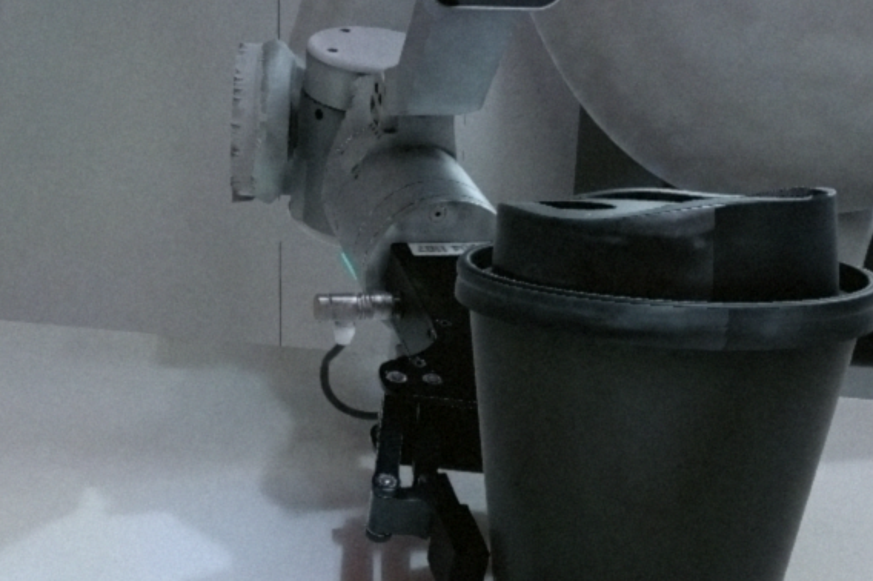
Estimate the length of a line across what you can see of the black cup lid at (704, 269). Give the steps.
Actual size: about 9.1 cm
Edges: (456, 271), (862, 268)
Size in pixels = sqrt((862 - 456)^2 + (271 - 268)^2) = 406 px
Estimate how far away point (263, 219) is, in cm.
139.9
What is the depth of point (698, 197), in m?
0.245
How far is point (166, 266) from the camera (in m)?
1.151
